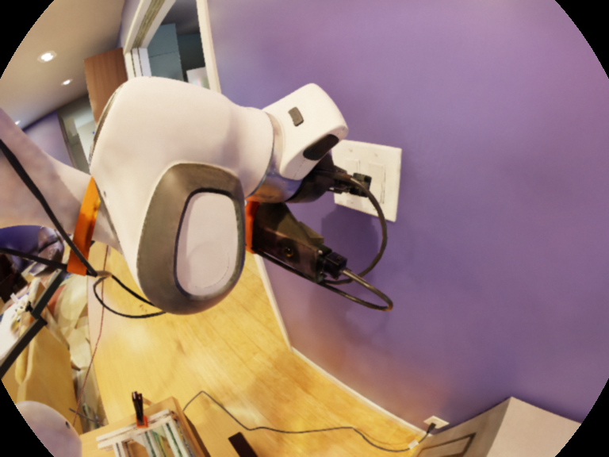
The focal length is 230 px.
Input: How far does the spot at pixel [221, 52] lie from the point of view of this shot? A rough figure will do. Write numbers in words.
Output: Eighteen inches.
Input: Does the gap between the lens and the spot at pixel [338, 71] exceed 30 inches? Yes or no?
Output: No.
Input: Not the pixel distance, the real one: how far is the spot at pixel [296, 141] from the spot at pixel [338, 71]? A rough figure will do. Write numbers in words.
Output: Nine inches.
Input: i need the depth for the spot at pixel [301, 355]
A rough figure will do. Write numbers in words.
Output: Forty-seven inches.
